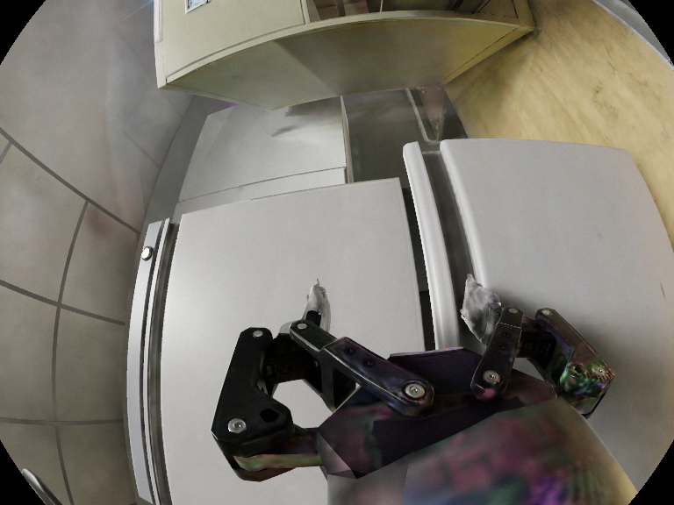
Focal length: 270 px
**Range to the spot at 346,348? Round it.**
9 cm

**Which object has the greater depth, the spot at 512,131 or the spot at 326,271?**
The spot at 512,131

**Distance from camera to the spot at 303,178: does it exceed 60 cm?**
Yep

